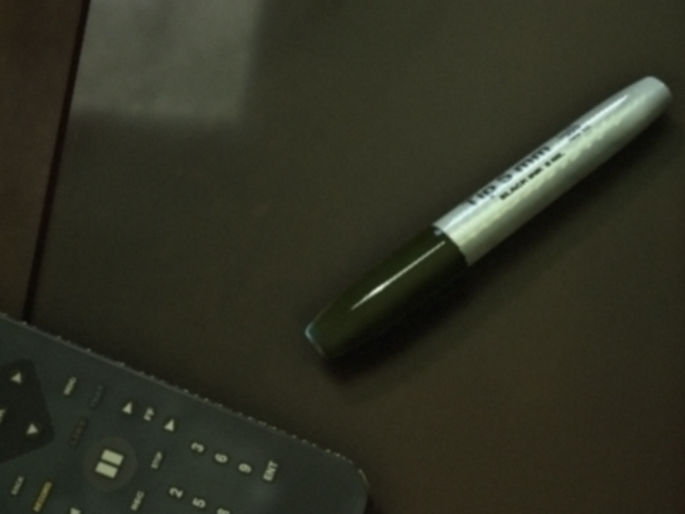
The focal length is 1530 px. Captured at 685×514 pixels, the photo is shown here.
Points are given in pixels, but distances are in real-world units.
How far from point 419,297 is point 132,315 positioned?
0.09 metres

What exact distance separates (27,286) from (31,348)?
4.2 cm

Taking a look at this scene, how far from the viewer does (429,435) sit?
456mm

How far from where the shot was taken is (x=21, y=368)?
44.9 centimetres

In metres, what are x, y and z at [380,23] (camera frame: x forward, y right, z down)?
(0.508, 0.013, -0.078)

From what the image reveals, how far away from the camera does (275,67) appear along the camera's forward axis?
506mm

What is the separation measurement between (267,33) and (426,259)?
10.7 centimetres

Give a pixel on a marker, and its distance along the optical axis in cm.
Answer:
(536, 171), 46.2 cm

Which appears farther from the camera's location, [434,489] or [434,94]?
[434,94]

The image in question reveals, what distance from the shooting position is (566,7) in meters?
0.50

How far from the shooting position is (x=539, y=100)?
1.611 feet

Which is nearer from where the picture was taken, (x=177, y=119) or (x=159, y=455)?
(x=159, y=455)

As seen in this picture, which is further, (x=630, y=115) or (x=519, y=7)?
(x=519, y=7)

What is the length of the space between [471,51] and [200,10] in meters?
0.09

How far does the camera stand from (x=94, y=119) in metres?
0.51

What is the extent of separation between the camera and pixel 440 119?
49.3 cm

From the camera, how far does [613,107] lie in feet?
1.54

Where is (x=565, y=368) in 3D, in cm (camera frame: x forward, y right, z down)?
(45.8, 6.7, 3.4)
